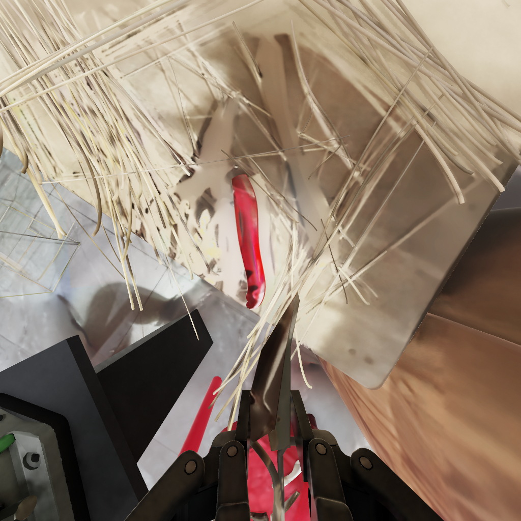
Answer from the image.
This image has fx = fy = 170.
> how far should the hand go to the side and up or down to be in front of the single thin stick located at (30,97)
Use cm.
24 cm left, then 27 cm up.
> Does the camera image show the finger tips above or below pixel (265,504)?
Above.
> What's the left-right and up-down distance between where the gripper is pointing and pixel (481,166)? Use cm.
23 cm right, then 21 cm up.
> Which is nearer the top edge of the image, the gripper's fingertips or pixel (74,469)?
The gripper's fingertips.
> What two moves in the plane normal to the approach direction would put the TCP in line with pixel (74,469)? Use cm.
19 cm left, then 10 cm down.
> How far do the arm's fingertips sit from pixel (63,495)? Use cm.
Approx. 22 cm.
